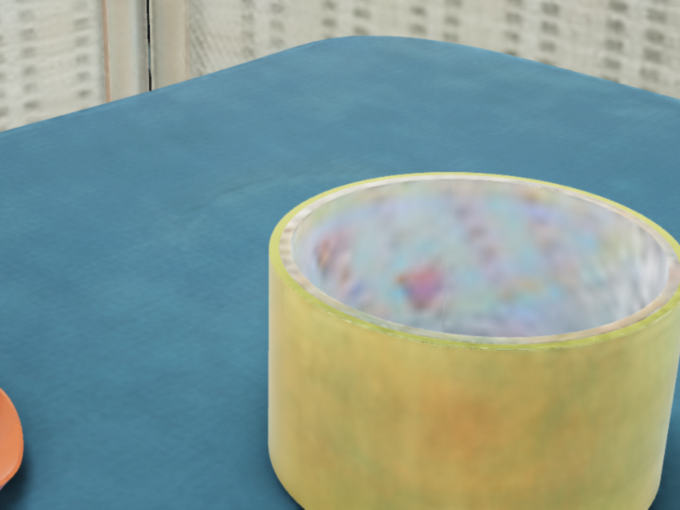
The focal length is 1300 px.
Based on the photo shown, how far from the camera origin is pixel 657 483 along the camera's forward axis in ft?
0.930

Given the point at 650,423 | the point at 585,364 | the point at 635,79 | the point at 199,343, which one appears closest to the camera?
the point at 585,364

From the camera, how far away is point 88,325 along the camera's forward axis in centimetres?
35.2

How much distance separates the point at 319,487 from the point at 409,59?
0.348m

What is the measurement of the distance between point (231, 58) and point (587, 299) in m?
0.611

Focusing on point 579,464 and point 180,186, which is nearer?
point 579,464

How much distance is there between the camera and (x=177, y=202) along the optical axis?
43.1cm

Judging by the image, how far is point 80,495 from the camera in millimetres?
282

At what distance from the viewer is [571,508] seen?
0.853ft

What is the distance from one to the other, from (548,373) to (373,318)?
3.5cm

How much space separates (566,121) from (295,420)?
0.909 feet

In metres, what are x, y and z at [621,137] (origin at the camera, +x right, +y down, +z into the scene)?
(0.108, -0.045, 0.500)

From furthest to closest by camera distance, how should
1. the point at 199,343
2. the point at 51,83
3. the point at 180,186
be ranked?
the point at 51,83 → the point at 180,186 → the point at 199,343

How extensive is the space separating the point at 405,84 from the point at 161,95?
0.340 feet

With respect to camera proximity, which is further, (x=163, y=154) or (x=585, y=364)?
(x=163, y=154)

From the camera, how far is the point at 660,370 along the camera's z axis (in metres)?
0.262

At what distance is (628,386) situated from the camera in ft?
0.834

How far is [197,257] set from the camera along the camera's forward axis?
39.2 cm

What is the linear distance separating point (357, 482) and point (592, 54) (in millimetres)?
575

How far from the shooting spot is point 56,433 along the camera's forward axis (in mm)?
303

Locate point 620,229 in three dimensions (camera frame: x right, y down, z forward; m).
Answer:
(0.065, -0.006, 0.301)

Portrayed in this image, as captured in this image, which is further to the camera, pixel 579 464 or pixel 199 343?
pixel 199 343

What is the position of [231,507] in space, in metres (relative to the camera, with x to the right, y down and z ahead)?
(-0.023, 0.054, 0.279)
